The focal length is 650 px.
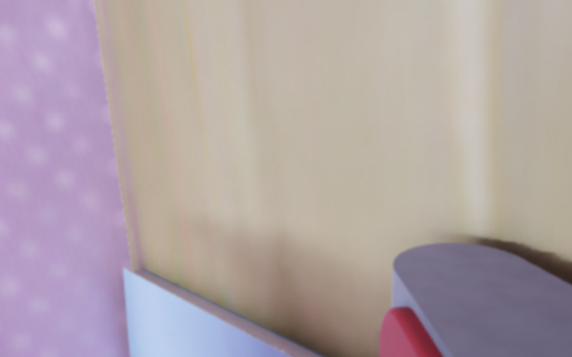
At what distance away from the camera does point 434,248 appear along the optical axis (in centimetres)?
9.8

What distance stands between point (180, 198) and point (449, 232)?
2.98 inches

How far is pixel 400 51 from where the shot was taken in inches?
4.33

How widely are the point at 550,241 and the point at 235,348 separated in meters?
0.079

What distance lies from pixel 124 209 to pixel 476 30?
0.116 m

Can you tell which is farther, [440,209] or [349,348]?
[349,348]

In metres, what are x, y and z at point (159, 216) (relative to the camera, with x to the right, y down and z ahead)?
(-0.034, 0.010, 0.171)

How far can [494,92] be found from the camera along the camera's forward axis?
10.0 centimetres

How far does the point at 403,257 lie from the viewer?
0.095m

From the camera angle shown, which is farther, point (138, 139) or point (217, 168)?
point (138, 139)

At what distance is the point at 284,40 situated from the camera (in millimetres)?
127

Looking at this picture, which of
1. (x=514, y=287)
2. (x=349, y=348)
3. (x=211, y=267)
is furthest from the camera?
(x=211, y=267)

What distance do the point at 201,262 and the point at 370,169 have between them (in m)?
0.061

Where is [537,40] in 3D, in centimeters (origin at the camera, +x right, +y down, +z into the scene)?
(3.6, -2.0, 9.4)

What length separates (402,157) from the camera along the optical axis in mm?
114

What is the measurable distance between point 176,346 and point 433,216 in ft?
0.284

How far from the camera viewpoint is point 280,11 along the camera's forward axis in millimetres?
126

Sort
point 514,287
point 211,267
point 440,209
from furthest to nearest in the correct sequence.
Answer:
point 211,267, point 440,209, point 514,287

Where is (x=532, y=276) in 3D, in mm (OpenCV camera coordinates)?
(33, 13, 88)

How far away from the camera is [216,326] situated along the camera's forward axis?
15.4 centimetres

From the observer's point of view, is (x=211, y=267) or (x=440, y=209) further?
(x=211, y=267)

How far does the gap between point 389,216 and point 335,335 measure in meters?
0.032

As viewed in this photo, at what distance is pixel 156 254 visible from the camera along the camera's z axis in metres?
0.177
